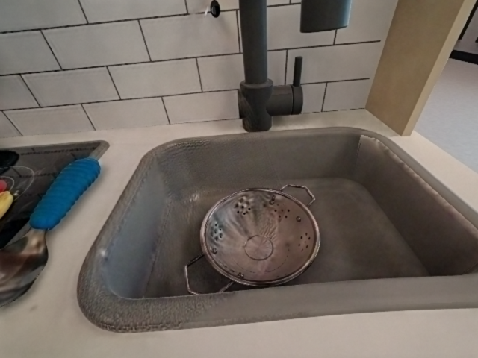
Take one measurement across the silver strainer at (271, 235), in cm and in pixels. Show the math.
True size ≈ 9.7 cm
Opposite edges: (201, 244), (319, 230)
Size in pixels = √((319 - 201)² + (244 - 230)²) = 119 px
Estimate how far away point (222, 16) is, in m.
0.208
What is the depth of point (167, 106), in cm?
26.3
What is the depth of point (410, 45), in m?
0.194
